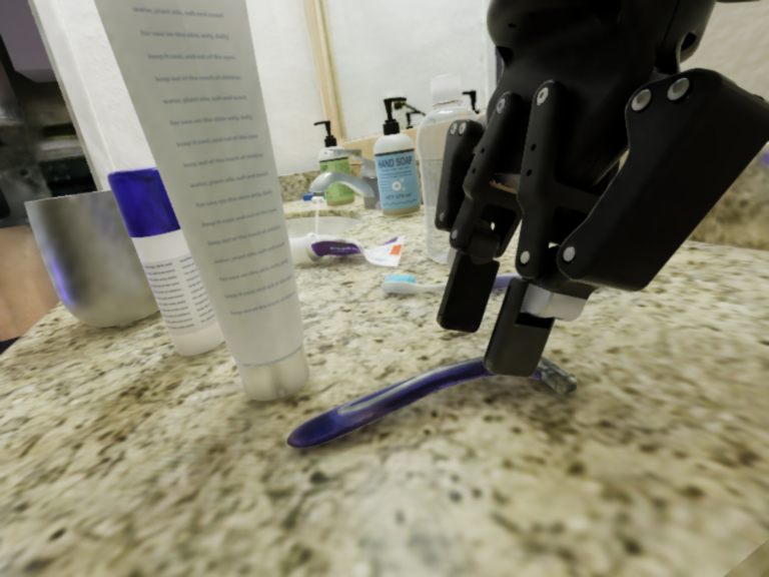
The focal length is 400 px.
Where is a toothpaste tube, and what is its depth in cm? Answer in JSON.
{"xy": [322, 241], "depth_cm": 42.3}
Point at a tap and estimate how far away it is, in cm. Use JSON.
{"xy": [365, 188], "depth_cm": 77.8}
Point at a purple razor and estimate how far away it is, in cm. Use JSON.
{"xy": [383, 407], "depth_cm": 16.4}
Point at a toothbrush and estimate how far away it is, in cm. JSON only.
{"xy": [395, 285], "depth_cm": 31.3}
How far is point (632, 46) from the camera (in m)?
0.116
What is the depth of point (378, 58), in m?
0.798
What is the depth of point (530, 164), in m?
0.138
